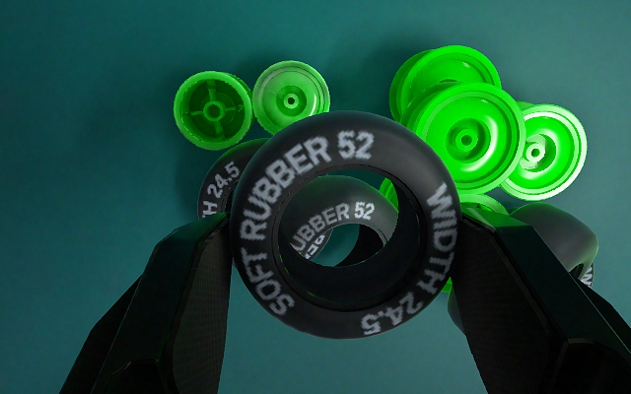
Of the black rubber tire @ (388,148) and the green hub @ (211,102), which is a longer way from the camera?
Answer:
That would be the green hub.
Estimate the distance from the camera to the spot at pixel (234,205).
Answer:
Its depth is about 90 mm.
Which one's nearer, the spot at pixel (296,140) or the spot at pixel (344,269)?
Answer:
The spot at pixel (296,140), I think.
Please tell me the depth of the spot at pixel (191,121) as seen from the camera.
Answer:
About 162 mm.
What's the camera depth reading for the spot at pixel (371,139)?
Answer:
The camera is 85 mm from the spot at pixel (371,139).
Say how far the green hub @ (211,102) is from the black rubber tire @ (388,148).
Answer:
Roughly 85 mm.
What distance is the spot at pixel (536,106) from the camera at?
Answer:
Close to 150 mm.
